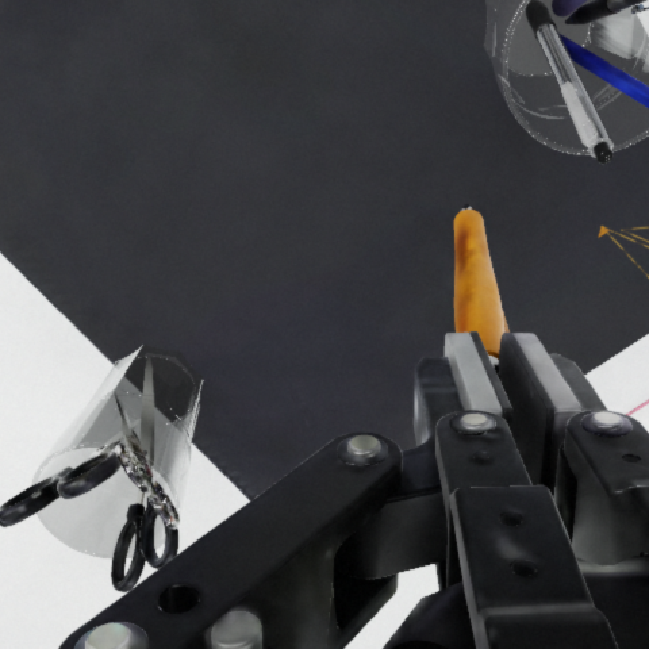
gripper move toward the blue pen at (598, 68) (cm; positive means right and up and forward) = [+8.6, +4.5, +21.2]
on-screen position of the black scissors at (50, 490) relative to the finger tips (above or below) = below
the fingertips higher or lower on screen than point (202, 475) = higher
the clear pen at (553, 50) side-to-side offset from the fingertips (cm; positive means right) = +6.9
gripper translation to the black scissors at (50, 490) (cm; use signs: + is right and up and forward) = [-17.0, -14.6, +17.4]
